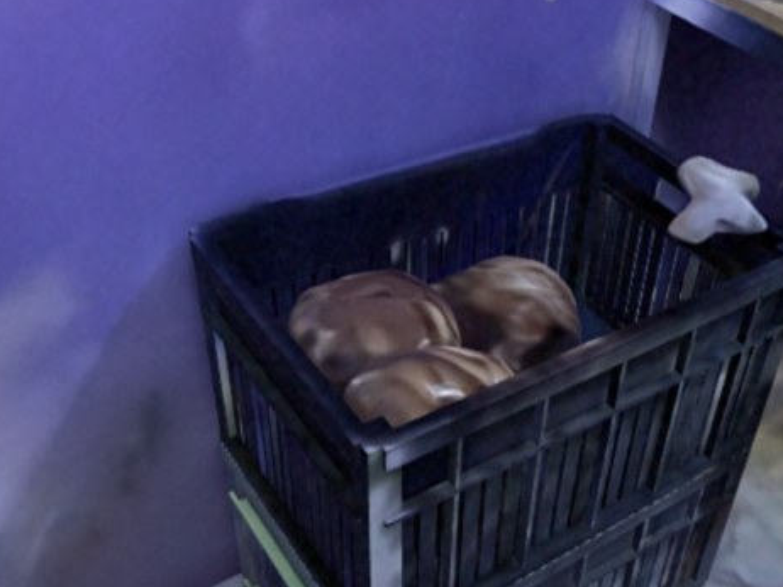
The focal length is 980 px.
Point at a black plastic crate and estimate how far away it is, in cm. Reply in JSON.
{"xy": [560, 445], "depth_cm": 95.7}
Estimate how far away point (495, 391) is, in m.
0.835
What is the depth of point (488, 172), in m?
1.171
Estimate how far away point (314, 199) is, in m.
1.035
